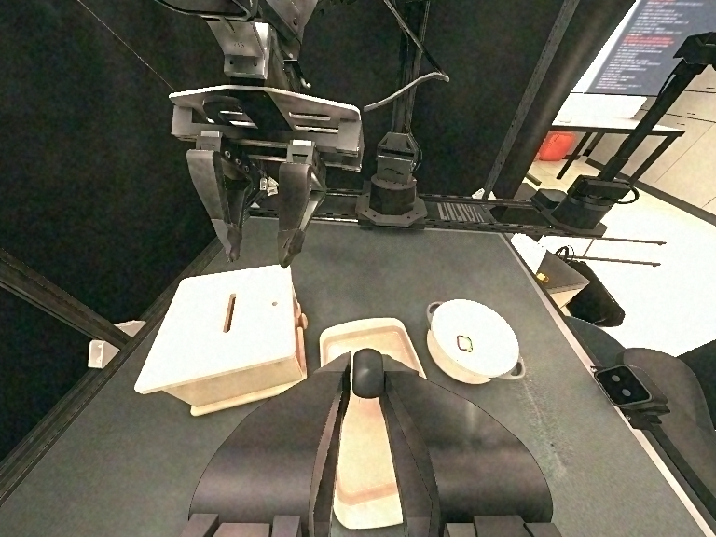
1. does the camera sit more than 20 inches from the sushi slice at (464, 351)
No
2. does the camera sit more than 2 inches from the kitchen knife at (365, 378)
Yes
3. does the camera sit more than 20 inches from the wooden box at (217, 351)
No
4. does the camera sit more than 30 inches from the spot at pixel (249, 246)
No
